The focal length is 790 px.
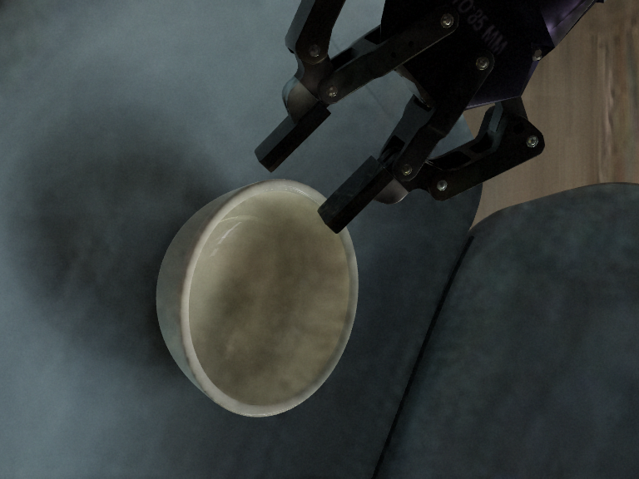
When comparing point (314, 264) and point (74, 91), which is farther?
point (314, 264)

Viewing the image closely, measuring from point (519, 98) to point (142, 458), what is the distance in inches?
11.04

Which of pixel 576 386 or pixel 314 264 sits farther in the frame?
pixel 576 386

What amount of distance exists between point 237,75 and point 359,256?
167mm

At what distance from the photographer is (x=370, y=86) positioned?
547 mm

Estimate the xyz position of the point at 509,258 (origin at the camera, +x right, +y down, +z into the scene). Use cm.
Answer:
(15.6, 1.5, 65.0)

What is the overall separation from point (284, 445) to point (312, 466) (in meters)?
0.034

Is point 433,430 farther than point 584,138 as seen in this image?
No

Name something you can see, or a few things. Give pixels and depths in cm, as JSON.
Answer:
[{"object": "white bowl", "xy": [252, 264], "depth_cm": 49.1}]

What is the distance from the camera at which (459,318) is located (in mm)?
646

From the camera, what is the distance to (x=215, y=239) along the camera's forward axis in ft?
1.537

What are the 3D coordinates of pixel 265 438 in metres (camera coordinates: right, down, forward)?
(-0.035, 0.129, 0.513)

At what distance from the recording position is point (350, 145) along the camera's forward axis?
551mm

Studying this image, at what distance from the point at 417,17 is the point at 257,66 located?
159mm

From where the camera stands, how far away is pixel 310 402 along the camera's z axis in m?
0.542

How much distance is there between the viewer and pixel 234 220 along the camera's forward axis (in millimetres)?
470

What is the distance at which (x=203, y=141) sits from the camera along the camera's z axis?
0.465 m

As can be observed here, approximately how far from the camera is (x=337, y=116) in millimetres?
536
